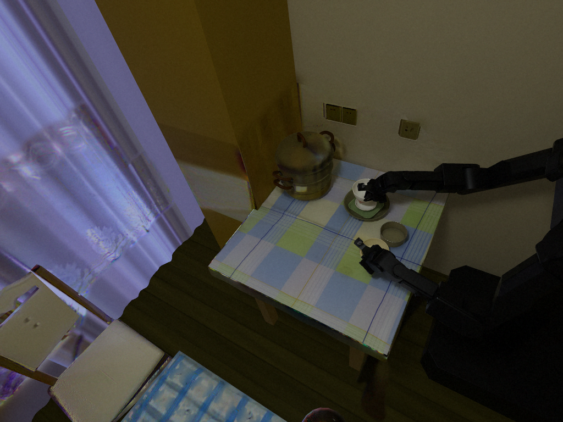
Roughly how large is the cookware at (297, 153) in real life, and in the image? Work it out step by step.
Actual size: about 27.1 cm
Edges: (275, 153), (334, 153)
Apparent size = 334 - 275 = 59 px
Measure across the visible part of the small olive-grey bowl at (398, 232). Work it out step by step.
Actual size: about 11.3 cm
Edges: (380, 234), (407, 234)
Apparent size = 407 - 380 = 27 px
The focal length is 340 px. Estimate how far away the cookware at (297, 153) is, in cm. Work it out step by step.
Distance = focal length * actual size / apparent size = 340 * 27.1 / 59 = 156.2 cm
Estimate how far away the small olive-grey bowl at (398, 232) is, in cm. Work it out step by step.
Distance = focal length * actual size / apparent size = 340 * 11.3 / 27 = 142.3 cm
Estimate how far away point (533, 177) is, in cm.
115.2
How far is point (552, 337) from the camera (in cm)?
158.0
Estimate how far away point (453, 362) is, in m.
1.569
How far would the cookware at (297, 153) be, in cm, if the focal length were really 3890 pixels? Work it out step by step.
Distance = focal length * actual size / apparent size = 3890 * 27.1 / 59 = 1786.8 cm
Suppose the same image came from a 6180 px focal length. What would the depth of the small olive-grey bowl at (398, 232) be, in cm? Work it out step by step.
Distance = focal length * actual size / apparent size = 6180 * 11.3 / 27 = 2586.4 cm
